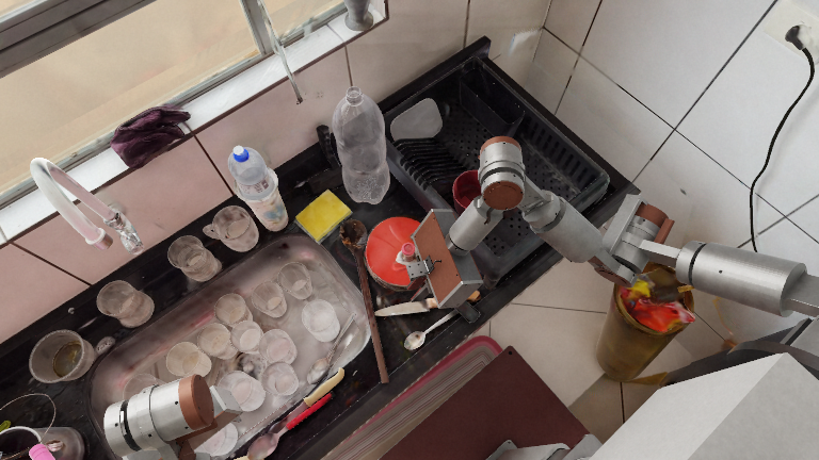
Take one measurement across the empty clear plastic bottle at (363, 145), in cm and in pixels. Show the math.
Real span: about 10.0 cm
Edges: (337, 150), (385, 141)
Span in the image = sqrt((385 - 337)^2 + (150 - 141)^2) = 49 px
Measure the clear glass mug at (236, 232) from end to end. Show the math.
Real span: about 10.6 cm
Edges: (216, 214), (252, 247)
Span in the image = sqrt((252 - 216)^2 + (247 - 214)^2) = 49 px
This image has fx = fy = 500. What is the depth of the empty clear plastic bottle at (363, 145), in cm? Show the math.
Distance from the camera = focal length * real span / span in the image = 500 * 10.0 / 49 = 102.0 cm
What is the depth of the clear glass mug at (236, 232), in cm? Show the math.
Distance from the camera = focal length * real span / span in the image = 500 * 10.6 / 49 = 108.2 cm
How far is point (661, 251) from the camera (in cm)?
85.3
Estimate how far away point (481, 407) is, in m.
1.538
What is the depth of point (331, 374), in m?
1.149
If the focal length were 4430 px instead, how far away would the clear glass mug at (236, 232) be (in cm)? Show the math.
Distance from the camera = focal length * real span / span in the image = 4430 * 10.6 / 49 = 958.3 cm
